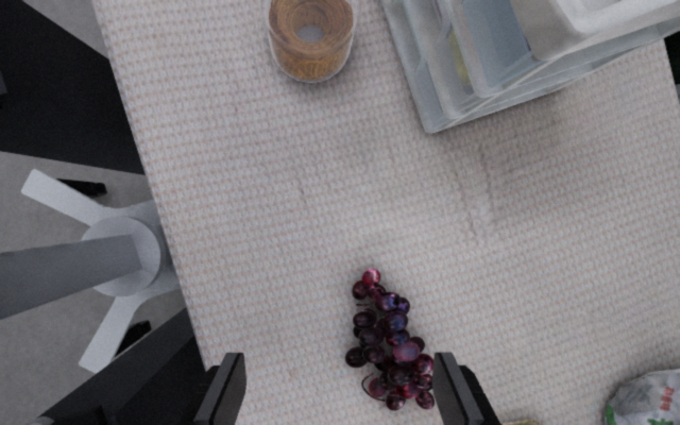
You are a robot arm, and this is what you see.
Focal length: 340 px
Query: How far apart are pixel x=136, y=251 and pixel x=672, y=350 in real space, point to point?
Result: Looks like 87.4 centimetres.
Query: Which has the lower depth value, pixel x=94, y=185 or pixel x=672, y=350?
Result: Pixel x=672, y=350 sits closer.
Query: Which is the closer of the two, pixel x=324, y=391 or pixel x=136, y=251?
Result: Pixel x=324, y=391, I think.
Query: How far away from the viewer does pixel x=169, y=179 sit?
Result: Approximately 36.3 centimetres.
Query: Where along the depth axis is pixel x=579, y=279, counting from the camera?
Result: About 38.7 centimetres.
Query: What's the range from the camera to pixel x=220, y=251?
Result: Somewhere near 36.7 centimetres.
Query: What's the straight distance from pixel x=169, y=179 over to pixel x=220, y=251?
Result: Around 9.4 centimetres.
